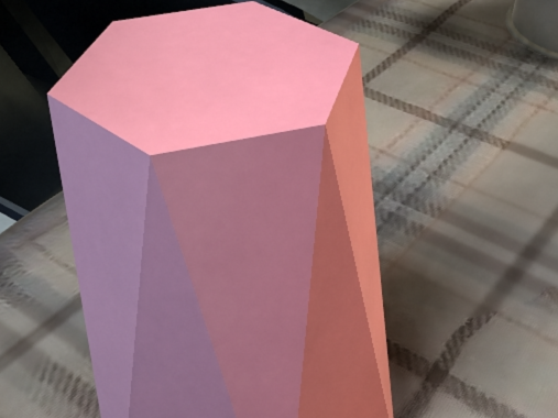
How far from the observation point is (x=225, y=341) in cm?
15.7

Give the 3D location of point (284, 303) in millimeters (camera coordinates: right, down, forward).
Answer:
(1, 16, 157)

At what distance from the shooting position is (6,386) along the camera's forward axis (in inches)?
9.09

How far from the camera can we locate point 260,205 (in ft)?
0.48

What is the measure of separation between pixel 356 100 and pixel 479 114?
0.17 metres

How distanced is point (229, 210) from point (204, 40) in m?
0.04

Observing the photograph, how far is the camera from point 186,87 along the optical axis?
6.02 inches

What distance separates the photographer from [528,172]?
11.60 inches

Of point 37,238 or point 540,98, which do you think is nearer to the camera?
point 37,238

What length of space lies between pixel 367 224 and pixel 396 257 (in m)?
0.09

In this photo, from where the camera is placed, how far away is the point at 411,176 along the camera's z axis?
0.29 m

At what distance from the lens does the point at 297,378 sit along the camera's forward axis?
0.17 m

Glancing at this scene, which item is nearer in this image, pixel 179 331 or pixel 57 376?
pixel 179 331

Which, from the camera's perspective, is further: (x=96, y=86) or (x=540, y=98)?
(x=540, y=98)

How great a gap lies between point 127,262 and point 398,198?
0.15 metres

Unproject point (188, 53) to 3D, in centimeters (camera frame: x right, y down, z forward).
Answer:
(-1.6, -2.8, 16.3)

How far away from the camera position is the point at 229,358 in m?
0.16
